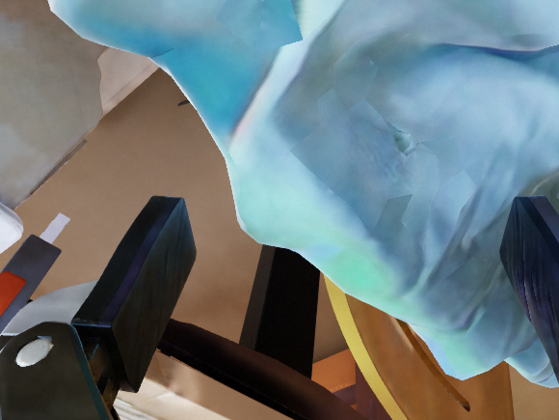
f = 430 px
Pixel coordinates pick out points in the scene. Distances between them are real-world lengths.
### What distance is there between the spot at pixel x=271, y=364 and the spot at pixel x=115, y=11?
0.556 meters

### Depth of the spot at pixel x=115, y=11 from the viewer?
0.083 meters

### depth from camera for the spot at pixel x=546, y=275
0.085 meters

